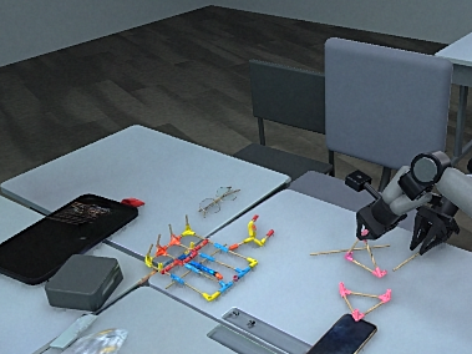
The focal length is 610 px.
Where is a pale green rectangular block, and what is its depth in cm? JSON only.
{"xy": [70, 338], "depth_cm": 118.8}
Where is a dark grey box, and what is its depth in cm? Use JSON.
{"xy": [72, 284], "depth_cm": 126.4}
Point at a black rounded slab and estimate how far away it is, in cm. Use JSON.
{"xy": [11, 259], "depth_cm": 141.1}
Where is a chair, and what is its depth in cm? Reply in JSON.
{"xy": [406, 106], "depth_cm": 187.4}
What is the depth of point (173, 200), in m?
1.65
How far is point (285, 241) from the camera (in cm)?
147.3
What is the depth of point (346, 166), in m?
3.13
